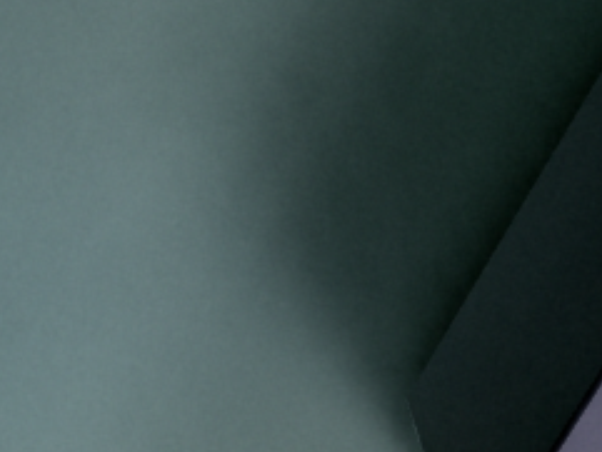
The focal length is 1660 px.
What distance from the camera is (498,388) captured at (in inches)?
31.46

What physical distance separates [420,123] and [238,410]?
19.8 cm

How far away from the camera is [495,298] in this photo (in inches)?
33.95

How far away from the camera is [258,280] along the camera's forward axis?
0.940 meters

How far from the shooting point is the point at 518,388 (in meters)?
0.775

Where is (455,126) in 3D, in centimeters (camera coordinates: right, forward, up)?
(8.5, 92.1, 5.5)

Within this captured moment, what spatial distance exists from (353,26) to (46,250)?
0.694 ft

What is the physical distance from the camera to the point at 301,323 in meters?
0.950

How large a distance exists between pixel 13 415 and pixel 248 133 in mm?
217

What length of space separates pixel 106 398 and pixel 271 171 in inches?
6.53

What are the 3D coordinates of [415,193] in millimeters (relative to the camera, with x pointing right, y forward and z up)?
(64, 931, 18)

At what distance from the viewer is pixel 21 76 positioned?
89.7 cm

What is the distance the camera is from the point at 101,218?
923mm

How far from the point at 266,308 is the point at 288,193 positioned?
0.069 metres

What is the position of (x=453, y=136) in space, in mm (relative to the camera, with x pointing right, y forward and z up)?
(83, 923, 49)

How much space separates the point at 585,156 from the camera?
837 millimetres

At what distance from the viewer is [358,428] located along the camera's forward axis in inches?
38.23

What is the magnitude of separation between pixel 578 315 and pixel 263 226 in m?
0.235
